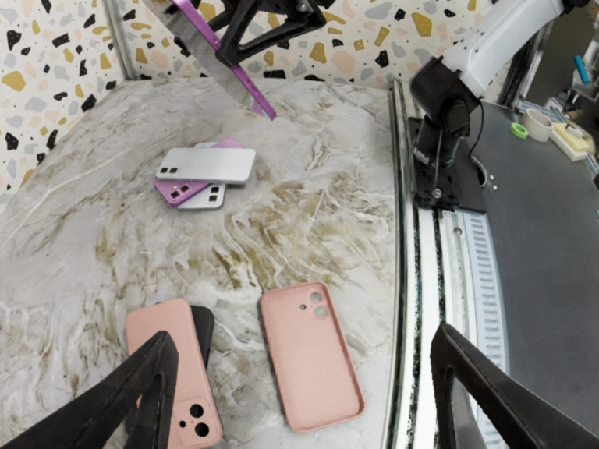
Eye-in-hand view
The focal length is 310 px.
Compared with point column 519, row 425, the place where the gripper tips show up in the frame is higher.
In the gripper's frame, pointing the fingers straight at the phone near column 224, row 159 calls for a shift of 11.3cm left and 5.7cm down.
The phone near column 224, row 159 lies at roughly 43.4cm from the camera.
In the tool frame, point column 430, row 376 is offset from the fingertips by 13.3cm right, 18.6cm down and 8.8cm forward.
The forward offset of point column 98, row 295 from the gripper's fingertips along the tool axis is 16.6cm.
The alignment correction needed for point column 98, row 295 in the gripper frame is 25.3cm left and 15.5cm down.
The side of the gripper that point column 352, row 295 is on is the right.
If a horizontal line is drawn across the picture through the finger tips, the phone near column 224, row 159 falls above it.
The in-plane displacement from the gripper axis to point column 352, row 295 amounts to 5.6cm right and 15.1cm down.
